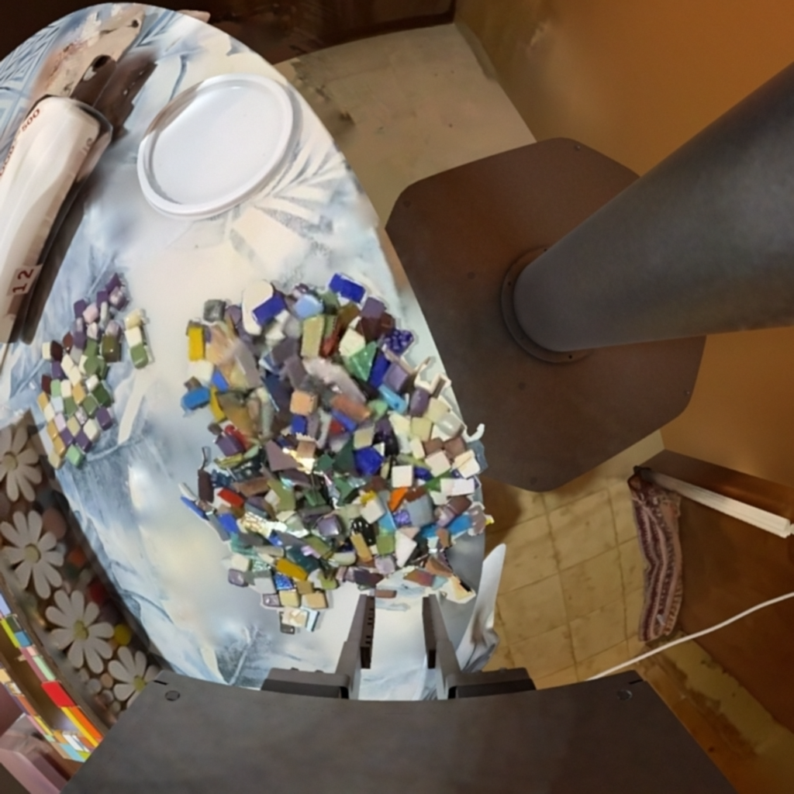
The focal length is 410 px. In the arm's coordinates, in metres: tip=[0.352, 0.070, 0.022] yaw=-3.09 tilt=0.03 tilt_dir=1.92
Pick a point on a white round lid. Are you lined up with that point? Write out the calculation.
White round lid: pixel (190, 164)
Going straight down, the gripper lands at: (397, 556)
Gap right in the image ~ -0.141 m
Gap up in the image ~ 0.258 m
Image right, in the arm's axes = (cos(yaw), sin(yaw)) = (cos(-3.09), sin(-3.09)) = (-0.999, -0.052)
Image up, in the arm's axes = (-sin(yaw), cos(yaw)) = (0.052, -0.999)
Move = gap right * image right + gap up * image up = -0.141 * (-0.999, -0.052) + 0.258 * (0.052, -0.999) = (0.154, -0.250) m
Goal = tip + move = (0.352, 0.070) + (0.154, -0.250) = (0.506, -0.180) m
Distance to move = sqrt(0.154**2 + (-0.250)**2) = 0.294 m
Lined up (within 0.02 m)? 0.294 >= 0.02, so no
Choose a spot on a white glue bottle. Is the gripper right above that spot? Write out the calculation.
White glue bottle: pixel (55, 174)
Going straight down, the gripper lands at: (397, 556)
Gap right in the image ~ -0.237 m
Gap up in the image ~ 0.257 m
Image right, in the arm's axes = (cos(yaw), sin(yaw)) = (cos(-3.09), sin(-3.09)) = (-0.999, -0.052)
Image up, in the arm's axes = (-sin(yaw), cos(yaw)) = (0.052, -0.999)
Move = gap right * image right + gap up * image up = -0.237 * (-0.999, -0.052) + 0.257 * (0.052, -0.999) = (0.250, -0.244) m
Goal = tip + move = (0.352, 0.070) + (0.250, -0.244) = (0.602, -0.174) m
Distance to move = sqrt(0.250**2 + (-0.244)**2) = 0.349 m
Lined up (within 0.02 m)? 0.349 >= 0.02, so no
